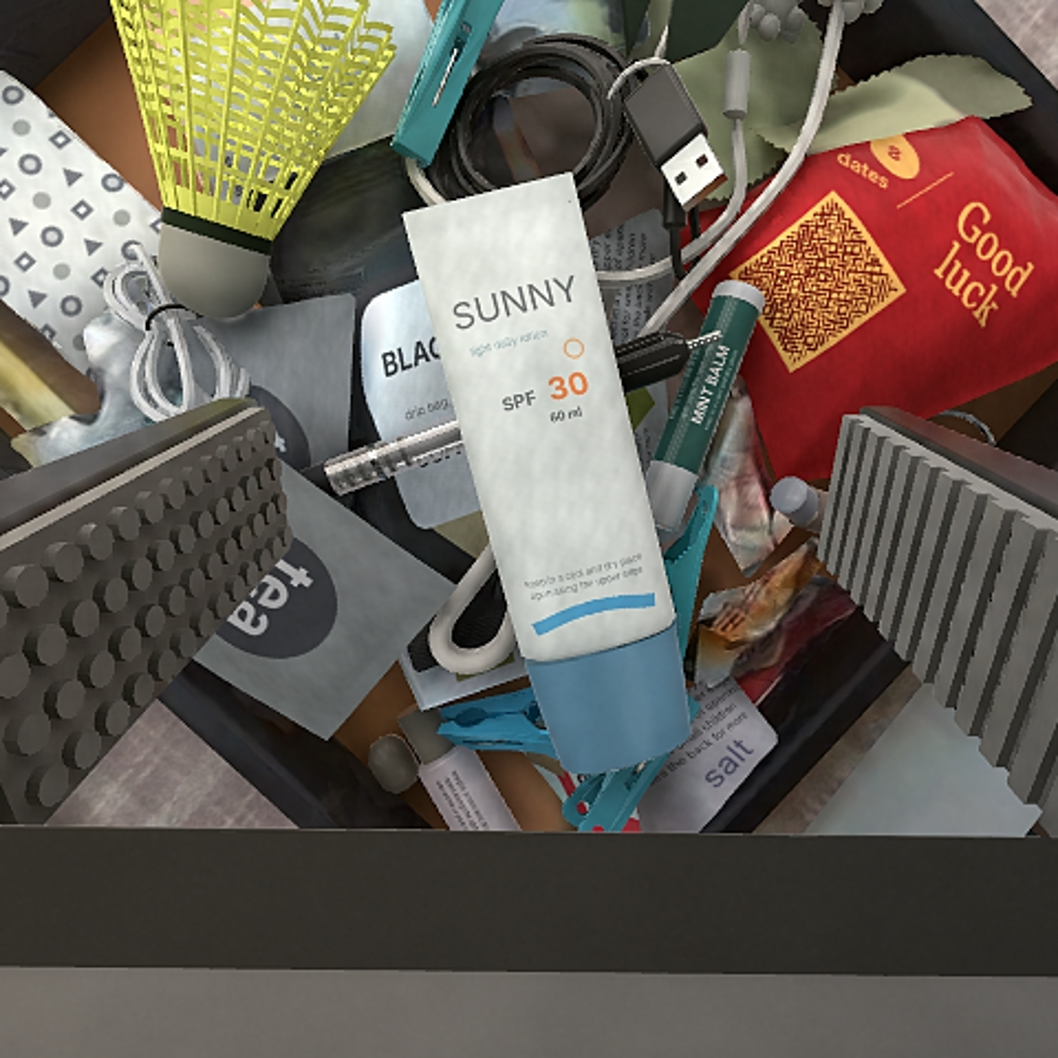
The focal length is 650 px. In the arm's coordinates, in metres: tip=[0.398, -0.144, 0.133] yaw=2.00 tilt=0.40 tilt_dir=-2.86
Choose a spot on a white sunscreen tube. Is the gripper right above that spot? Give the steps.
White sunscreen tube: at (574, 596)
Spot straight below the gripper: (544, 480)
Error right in the image ≈ 0.007 m
Error up in the image ≈ -0.027 m
Image right, in the arm's axes = (cos(yaw), sin(yaw)) = (cos(2.00), sin(2.00)) = (-0.416, 0.909)
Image up, in the arm's axes = (-sin(yaw), cos(yaw)) = (-0.909, -0.416)
Move = error right × image right + error up × image up = 0.007 × (-0.416, 0.909) + (-0.027) × (-0.909, -0.416) = (0.022, 0.018) m
Target = tip + move = (0.398, -0.144) + (0.022, 0.018) = (0.420, -0.126) m
Length of the move = √(0.022² + 0.018²) = 0.028 m
Lined up (within 0.02 m)? 0.028 ≥ 0.02, so no
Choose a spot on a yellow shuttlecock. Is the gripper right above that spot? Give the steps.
Yellow shuttlecock: at (208, 258)
Spot straight below the gripper: (544, 480)
Error right in the image ≈ -0.085 m
Error up in the image ≈ 0.055 m
Image right, in the arm's axes = (cos(yaw), sin(yaw)) = (cos(2.00), sin(2.00)) = (-0.416, 0.909)
Image up, in the arm's axes = (-sin(yaw), cos(yaw)) = (-0.909, -0.416)
Move = error right × image right + error up × image up = -0.085 × (-0.416, 0.909) + 0.055 × (-0.909, -0.416) = (-0.015, -0.100) m
Target = tip + move = (0.398, -0.144) + (-0.015, -0.100) = (0.383, -0.244) m
Length of the move = √((-0.015)² + (-0.100)²) = 0.101 m
Lined up (within 0.02 m)? 0.101 ≥ 0.02, so no
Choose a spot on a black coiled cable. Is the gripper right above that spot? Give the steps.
Black coiled cable: at (693, 166)
Spot straight below the gripper: (544, 480)
Error right in the image ≈ 0.035 m
Error up in the image ≈ 0.077 m
Image right, in the arm's axes = (cos(yaw), sin(yaw)) = (cos(2.00), sin(2.00)) = (-0.416, 0.909)
Image up, in the arm's axes = (-sin(yaw), cos(yaw)) = (-0.909, -0.416)
Move = error right × image right + error up × image up = 0.035 × (-0.416, 0.909) + 0.077 × (-0.909, -0.416) = (-0.085, 0.000) m
Target = tip + move = (0.398, -0.144) + (-0.085, 0.000) = (0.313, -0.144) m
Length of the move = √((-0.085)² + 0.000²) = 0.085 m
Lined up (within 0.02 m)? 0.085 ≥ 0.02, so no
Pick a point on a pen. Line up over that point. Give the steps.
Pen: at (380, 457)
Spot straight below the gripper: (544, 480)
Error right in the image ≈ -0.042 m
Error up in the image ≈ 0.006 m
Image right, in the arm's axes = (cos(yaw), sin(yaw)) = (cos(2.00), sin(2.00)) = (-0.416, 0.909)
Image up, in the arm's axes = (-sin(yaw), cos(yaw)) = (-0.909, -0.416)
Move = error right × image right + error up × image up = -0.042 × (-0.416, 0.909) + 0.006 × (-0.909, -0.416) = (0.012, -0.041) m
Target = tip + move = (0.398, -0.144) + (0.012, -0.041) = (0.410, -0.185) m
Length of the move = √(0.012² + (-0.041)²) = 0.043 m
Lined up already (within 0.02 m)? 0.043 ≥ 0.02, so no
